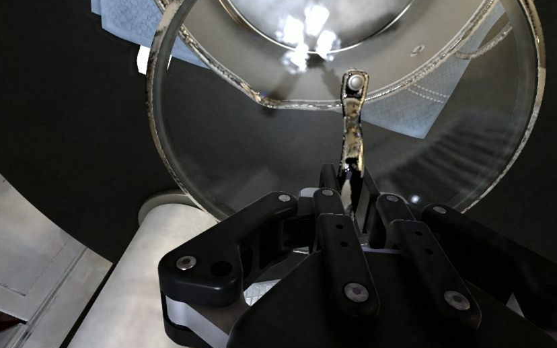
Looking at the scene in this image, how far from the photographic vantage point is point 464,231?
0.107 meters

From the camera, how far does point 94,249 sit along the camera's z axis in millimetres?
602

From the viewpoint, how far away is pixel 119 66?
362mm

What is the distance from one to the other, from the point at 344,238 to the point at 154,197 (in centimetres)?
44.5

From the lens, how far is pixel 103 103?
0.397 meters

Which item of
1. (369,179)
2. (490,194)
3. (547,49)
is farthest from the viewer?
(490,194)

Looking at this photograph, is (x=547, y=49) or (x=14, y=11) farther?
(x=14, y=11)

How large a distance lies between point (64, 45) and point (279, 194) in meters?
0.371

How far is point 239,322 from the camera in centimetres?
7.3

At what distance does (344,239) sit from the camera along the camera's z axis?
90 millimetres

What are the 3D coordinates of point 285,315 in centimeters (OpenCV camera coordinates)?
(0.2, 3.4, 7.3)

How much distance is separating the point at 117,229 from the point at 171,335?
0.536m

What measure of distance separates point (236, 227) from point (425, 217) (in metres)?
0.076

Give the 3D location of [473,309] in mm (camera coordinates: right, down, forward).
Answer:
(47, 32, 69)

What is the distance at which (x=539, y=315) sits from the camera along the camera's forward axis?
80mm

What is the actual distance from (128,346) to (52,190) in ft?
1.039

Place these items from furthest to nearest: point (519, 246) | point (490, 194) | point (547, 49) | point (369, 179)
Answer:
1. point (490, 194)
2. point (547, 49)
3. point (369, 179)
4. point (519, 246)

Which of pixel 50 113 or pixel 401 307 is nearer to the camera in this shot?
pixel 401 307

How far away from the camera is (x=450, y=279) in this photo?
77mm

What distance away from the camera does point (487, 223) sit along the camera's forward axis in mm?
472

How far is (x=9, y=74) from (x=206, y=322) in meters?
0.463

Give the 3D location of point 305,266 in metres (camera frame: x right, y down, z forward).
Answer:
(0.008, 0.027, 0.088)
